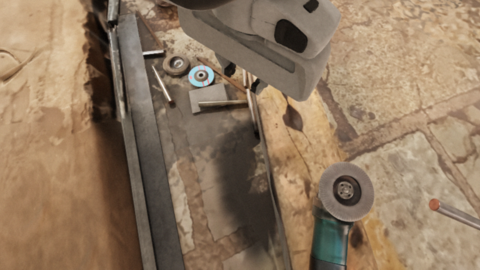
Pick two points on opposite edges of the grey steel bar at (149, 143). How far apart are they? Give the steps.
Physical span ≈ 6.8 cm
Opposite edges: (136, 146), (160, 141)
Apparent span = √((160 − 136)² + (146 − 141)²) = 25 px
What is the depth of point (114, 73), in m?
0.628
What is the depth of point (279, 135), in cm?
47.8
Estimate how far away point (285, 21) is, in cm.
16.2
